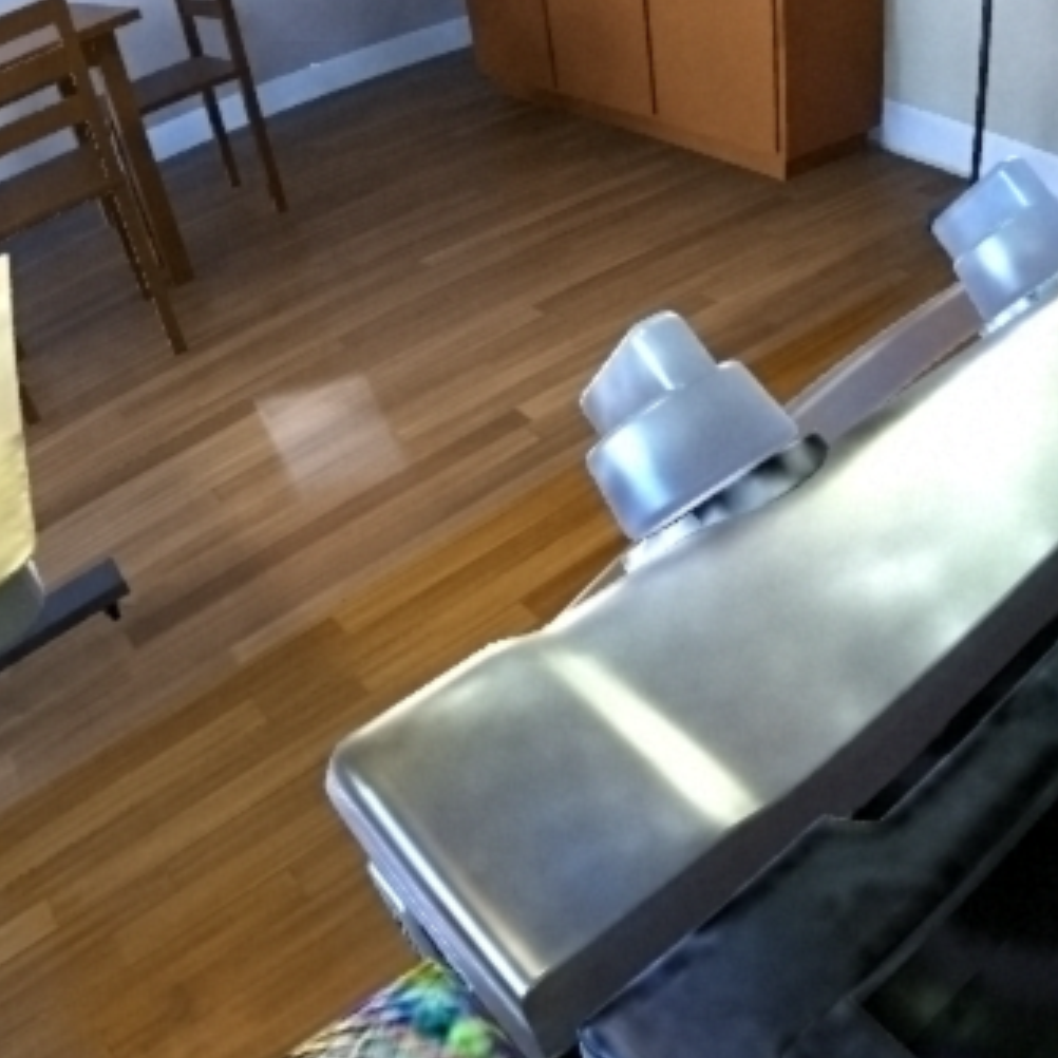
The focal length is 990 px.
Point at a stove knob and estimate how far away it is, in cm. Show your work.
Position in the image: (654, 381)
Edges: (589, 466), (742, 364)
Size in the image = √((742 - 589)² + (466 - 364)²) = 184 px
True size ≈ 3.7 cm
Distance from the camera = focal length × true size / size in the image = 990 × 3.7 / 184 = 19.9 cm
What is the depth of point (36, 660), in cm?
150.3
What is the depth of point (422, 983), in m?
0.14
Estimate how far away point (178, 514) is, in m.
1.72
